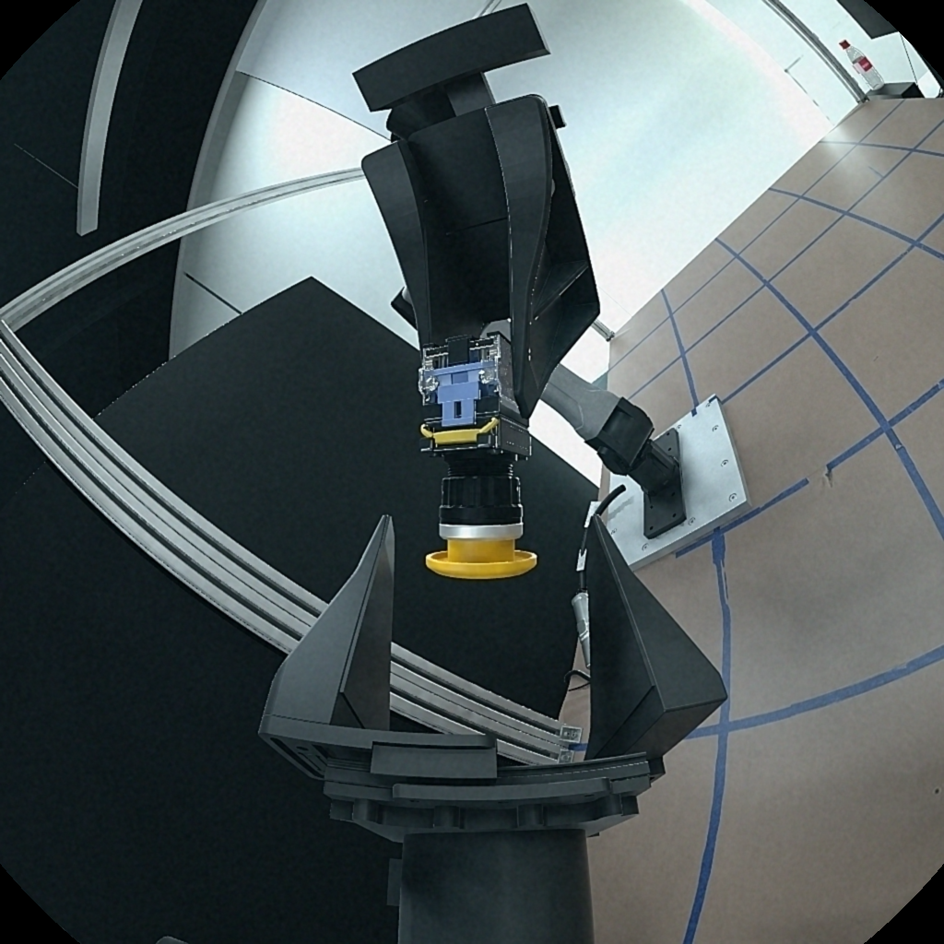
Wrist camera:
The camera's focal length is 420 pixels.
Operator: How far do I shift left or right to line up with the surface at column 421, row 286? No need to be exact.
Robot: left by 3 centimetres
Operator: Is the surface at column 159, row 561 leftward or rightward of the gripper?
Robot: left
Operator: Give the depth of the surface at column 421, row 286 relative to the camera. No need to be exact.
Robot: approx. 15 centimetres
Operator: Give the distance from the end effector fingertips to the surface at column 517, row 389. No need to be exact.
Robot: approx. 5 centimetres
